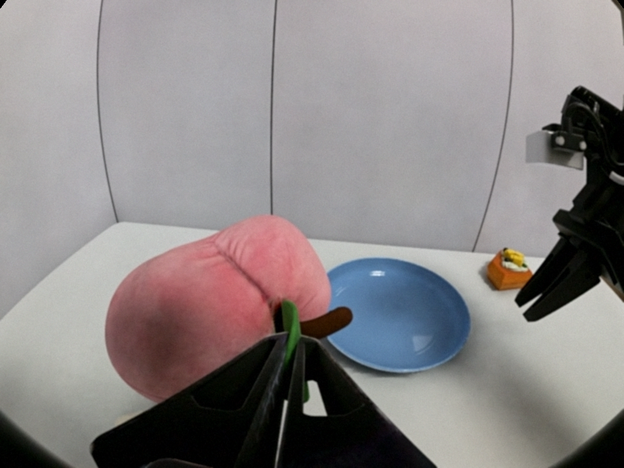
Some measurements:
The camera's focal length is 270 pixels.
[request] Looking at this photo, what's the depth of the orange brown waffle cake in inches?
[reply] 13.6
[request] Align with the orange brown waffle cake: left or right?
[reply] right
